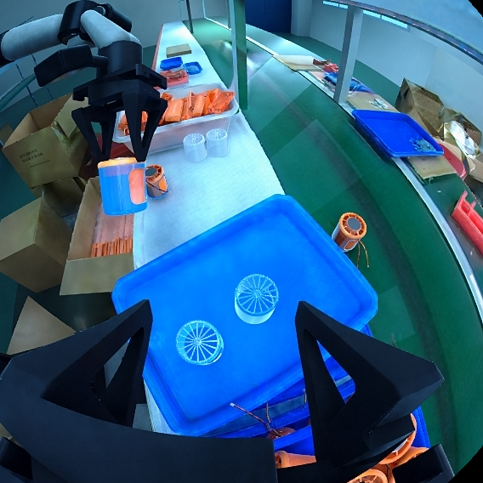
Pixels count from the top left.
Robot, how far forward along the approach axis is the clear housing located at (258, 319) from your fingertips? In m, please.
0.125 metres
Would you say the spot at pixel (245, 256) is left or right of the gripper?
right
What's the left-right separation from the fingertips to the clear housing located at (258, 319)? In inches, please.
1.7 inches right
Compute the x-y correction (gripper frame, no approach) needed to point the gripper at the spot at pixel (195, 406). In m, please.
0.035 metres left, 0.227 metres down
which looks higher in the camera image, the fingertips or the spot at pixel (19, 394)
the fingertips
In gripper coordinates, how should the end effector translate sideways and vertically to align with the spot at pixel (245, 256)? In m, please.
0.033 metres right, 0.095 metres down
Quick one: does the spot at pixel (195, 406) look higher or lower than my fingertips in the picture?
lower
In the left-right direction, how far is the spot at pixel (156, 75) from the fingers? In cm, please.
7.5 centimetres left
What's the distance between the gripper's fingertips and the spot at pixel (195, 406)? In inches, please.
9.3 inches
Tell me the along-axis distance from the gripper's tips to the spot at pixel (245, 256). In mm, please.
231 millimetres
